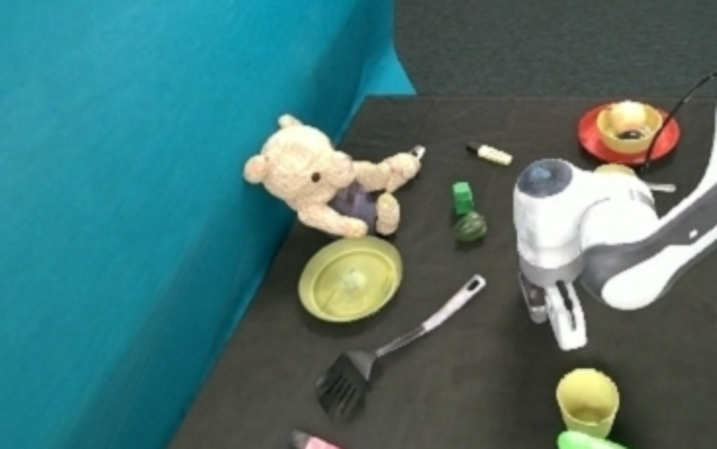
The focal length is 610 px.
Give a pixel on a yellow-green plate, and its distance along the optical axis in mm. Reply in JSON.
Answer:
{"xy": [335, 269], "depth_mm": 1136}

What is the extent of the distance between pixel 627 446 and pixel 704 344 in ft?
0.643

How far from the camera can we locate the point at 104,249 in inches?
30.51

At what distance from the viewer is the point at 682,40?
2.238 meters

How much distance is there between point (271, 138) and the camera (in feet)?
3.496

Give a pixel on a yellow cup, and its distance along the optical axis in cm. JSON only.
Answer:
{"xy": [592, 412], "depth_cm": 83.5}

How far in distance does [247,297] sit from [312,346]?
0.708 feet

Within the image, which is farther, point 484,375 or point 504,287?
point 504,287

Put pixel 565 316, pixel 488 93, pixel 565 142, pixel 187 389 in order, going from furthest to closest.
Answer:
pixel 488 93, pixel 565 142, pixel 187 389, pixel 565 316

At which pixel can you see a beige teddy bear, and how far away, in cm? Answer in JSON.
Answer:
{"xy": [308, 179], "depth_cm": 103.3}

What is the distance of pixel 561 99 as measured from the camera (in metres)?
1.309

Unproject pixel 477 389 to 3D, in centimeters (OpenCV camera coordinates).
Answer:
(17.7, 24.1, 90.8)

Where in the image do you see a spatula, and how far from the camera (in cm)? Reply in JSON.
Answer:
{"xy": [359, 375], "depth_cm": 93.1}

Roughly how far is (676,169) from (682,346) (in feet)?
1.238

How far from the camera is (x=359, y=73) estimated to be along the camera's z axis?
1.513 metres

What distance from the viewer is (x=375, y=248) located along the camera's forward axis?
1141mm

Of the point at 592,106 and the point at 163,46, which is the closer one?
the point at 163,46

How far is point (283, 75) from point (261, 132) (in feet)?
0.395

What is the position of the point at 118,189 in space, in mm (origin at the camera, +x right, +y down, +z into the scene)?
(-296, -46, 782)

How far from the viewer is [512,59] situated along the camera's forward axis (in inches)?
95.74

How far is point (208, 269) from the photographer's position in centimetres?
100.3
